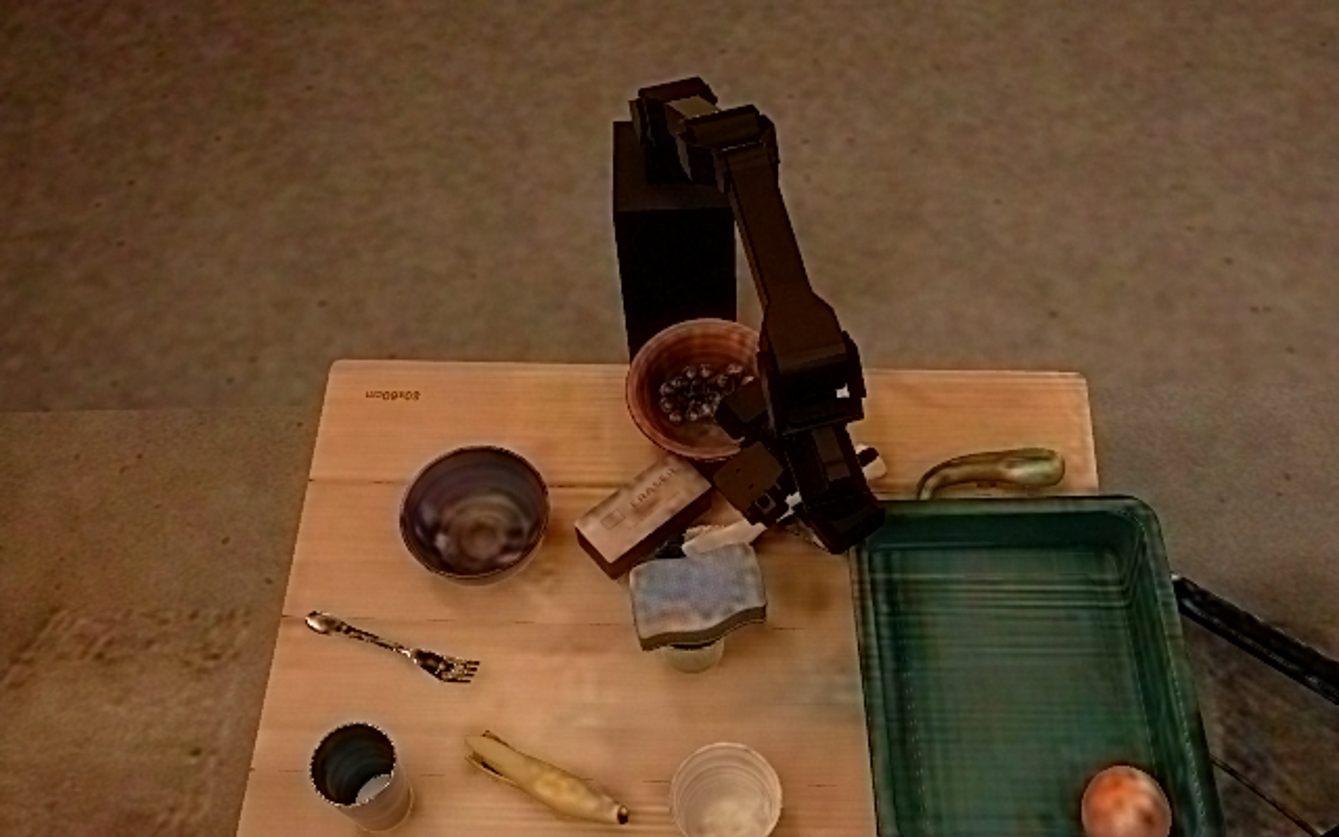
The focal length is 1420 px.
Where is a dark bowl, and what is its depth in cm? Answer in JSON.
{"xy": [473, 517], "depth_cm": 140.8}
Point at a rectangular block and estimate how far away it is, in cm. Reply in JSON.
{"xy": [676, 488], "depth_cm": 137.4}
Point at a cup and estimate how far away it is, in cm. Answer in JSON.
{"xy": [373, 766], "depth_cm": 126.5}
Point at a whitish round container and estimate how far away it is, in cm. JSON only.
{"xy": [747, 806], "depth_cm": 124.7}
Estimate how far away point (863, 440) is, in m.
1.443
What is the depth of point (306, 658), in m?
1.344
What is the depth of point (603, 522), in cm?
135.8
